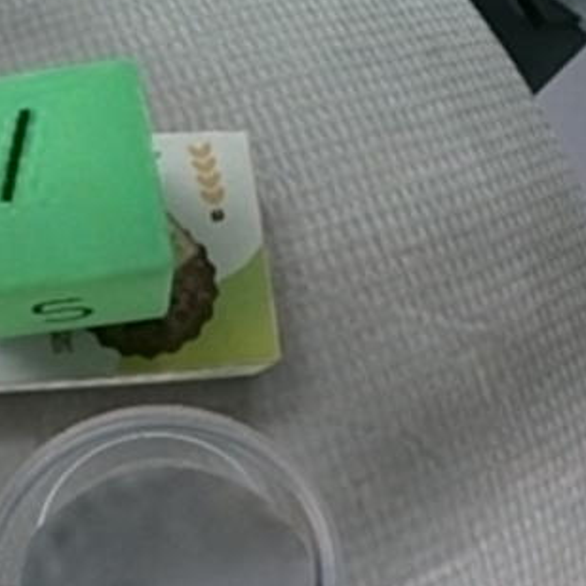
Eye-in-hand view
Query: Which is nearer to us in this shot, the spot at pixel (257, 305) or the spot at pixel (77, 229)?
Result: the spot at pixel (77, 229)
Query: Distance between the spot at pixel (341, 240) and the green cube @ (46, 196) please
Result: 175mm
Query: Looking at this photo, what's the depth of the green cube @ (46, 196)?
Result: 138mm
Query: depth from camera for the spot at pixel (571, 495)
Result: 291mm
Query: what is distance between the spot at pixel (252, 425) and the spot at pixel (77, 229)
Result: 146mm
